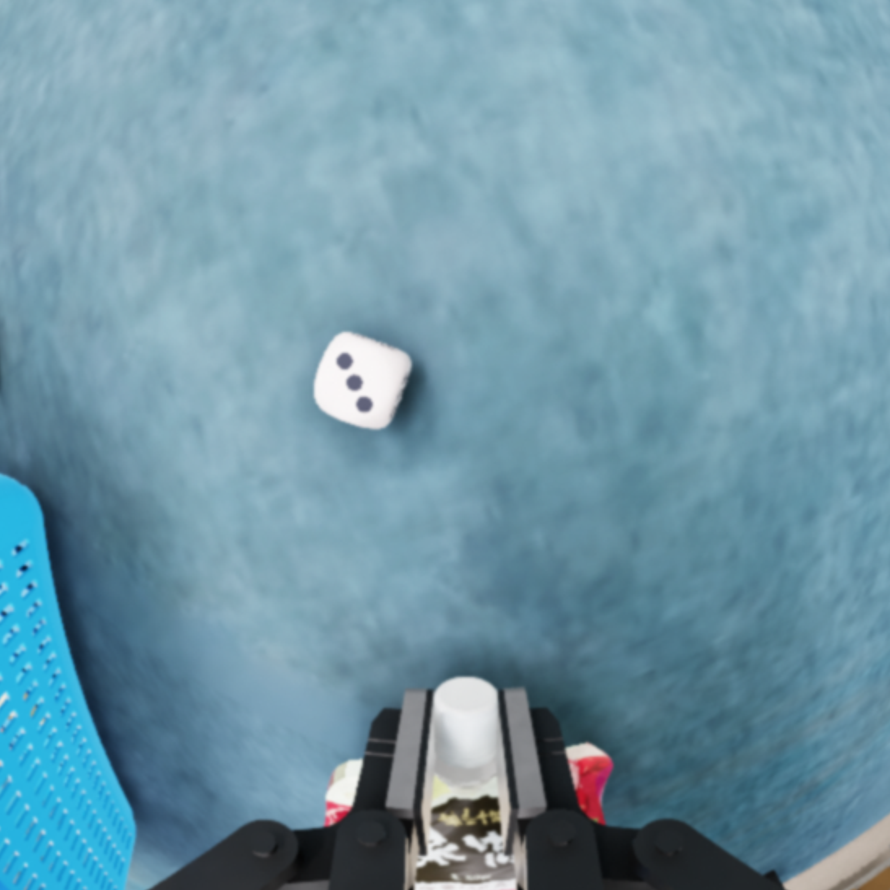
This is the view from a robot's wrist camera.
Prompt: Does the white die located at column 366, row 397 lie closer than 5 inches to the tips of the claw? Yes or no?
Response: yes

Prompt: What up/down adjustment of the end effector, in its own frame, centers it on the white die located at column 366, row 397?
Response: up: 3.1 inches

